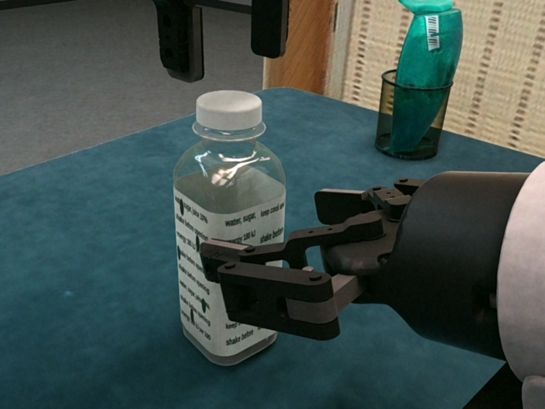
Camera distance of point column 399, row 260?
approx. 0.23 metres
Would you say point column 316, row 353 lies more than 0.8 metres from where the camera is? Answer yes or no.
no
What depth would a depth sensor at the camera report for point column 205, row 365?
approx. 0.40 metres
